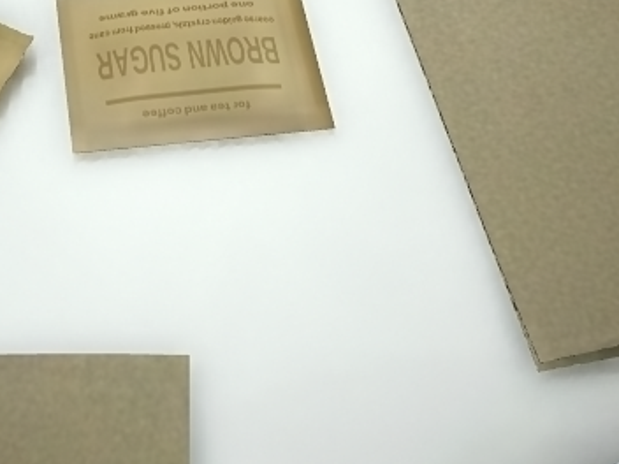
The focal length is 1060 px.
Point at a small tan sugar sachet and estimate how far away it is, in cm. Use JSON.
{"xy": [243, 29], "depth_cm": 26.1}
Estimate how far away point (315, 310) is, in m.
0.229
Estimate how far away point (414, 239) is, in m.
0.236
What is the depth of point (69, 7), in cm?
26.8
